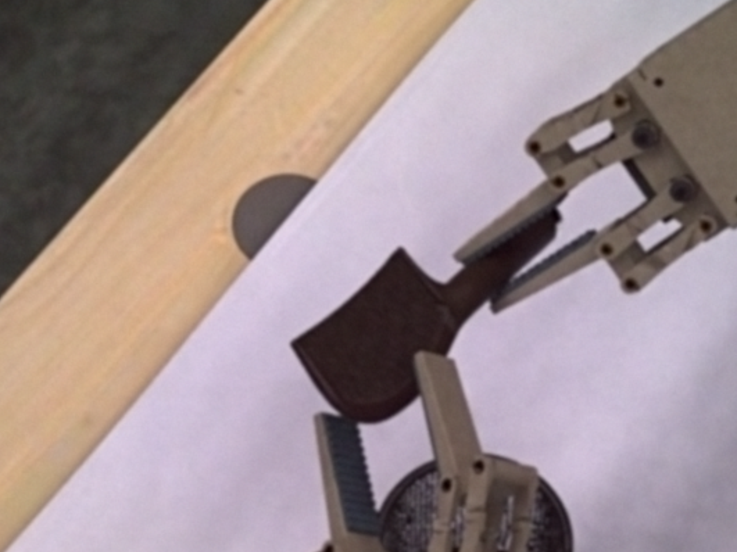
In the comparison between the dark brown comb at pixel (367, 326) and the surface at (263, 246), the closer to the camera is the dark brown comb at pixel (367, 326).
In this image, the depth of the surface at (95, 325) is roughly 1.90 meters.
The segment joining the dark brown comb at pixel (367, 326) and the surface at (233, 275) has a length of 0.33 meters.
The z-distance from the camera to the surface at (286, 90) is 1.96 meters.
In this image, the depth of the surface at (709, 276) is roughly 1.88 meters.
